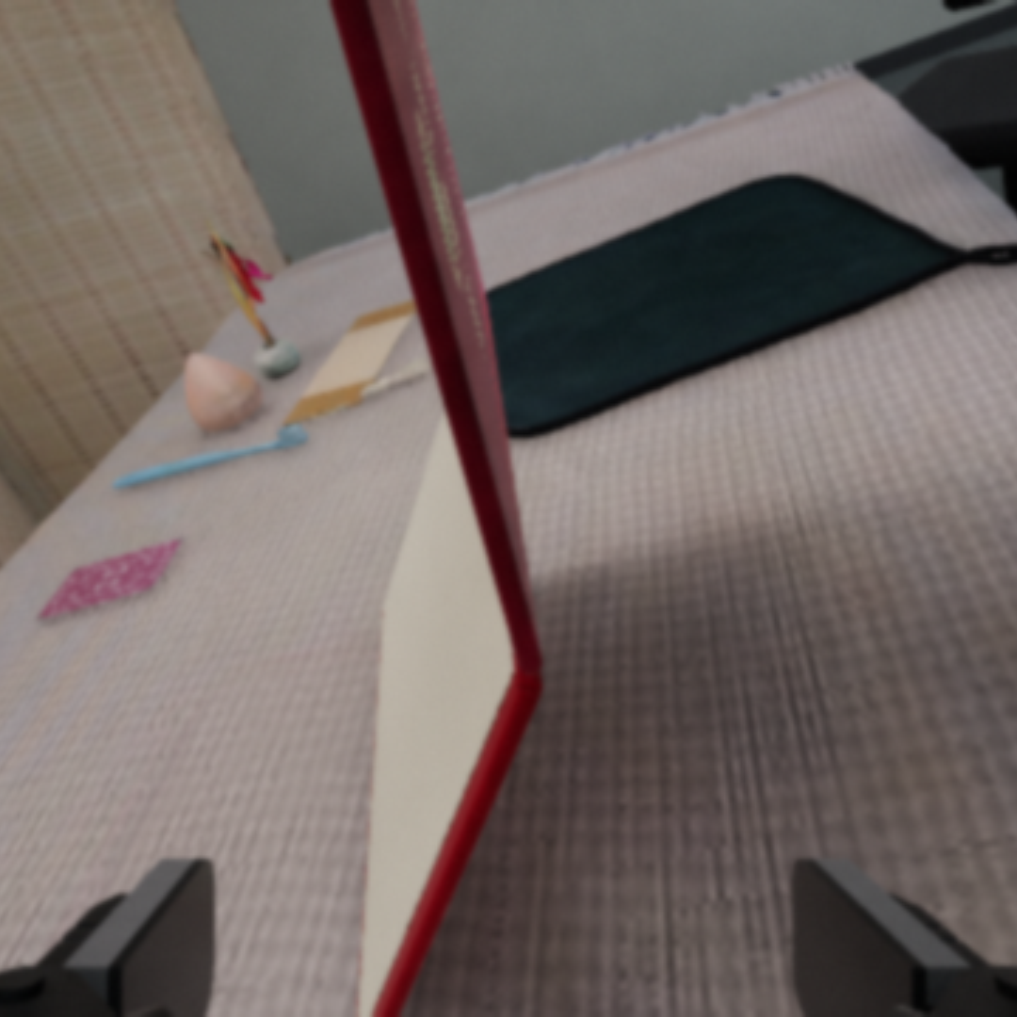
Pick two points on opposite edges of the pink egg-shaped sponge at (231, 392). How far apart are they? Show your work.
Real span ≈ 6.1 cm
Endpoints: (187, 392), (262, 392)
Span in the image = 262 − 187 = 75 px
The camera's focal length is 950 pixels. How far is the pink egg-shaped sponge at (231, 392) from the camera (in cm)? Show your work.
Depth = focal length × real span ÷ span in the image = 950 × 6.1 ÷ 75 = 77.3 cm
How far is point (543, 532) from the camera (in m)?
0.482
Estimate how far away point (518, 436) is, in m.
0.574
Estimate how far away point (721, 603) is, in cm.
38.7
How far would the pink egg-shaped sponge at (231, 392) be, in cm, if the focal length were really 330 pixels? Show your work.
Depth = focal length × real span ÷ span in the image = 330 × 6.1 ÷ 75 = 26.8 cm
